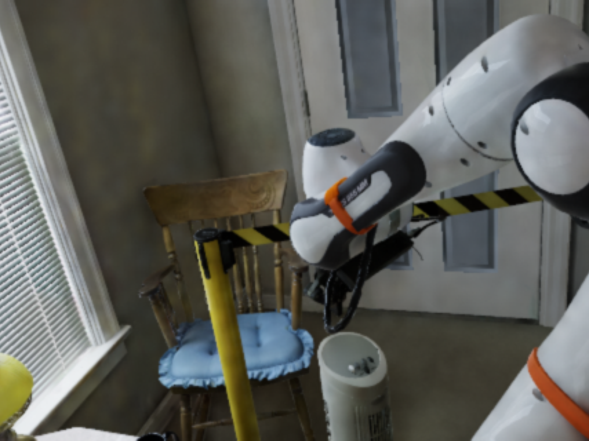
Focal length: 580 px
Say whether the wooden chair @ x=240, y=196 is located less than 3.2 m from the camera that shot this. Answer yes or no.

yes

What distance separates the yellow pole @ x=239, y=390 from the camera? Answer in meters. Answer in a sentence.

The camera is separated from the yellow pole @ x=239, y=390 by 1.49 m.

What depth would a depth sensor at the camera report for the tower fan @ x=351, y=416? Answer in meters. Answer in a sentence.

The estimated depth of the tower fan @ x=351, y=416 from the camera is 1.29 m.

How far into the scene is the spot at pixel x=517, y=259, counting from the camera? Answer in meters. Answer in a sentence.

In camera coordinates, the spot at pixel x=517, y=259 has a depth of 2.39 m.

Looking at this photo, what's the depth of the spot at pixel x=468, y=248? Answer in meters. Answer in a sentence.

The distance from the camera to the spot at pixel x=468, y=248 is 2.44 m.

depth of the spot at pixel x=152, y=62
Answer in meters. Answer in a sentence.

From the viewpoint of this photo, the spot at pixel x=152, y=62 is 2.14 m away.

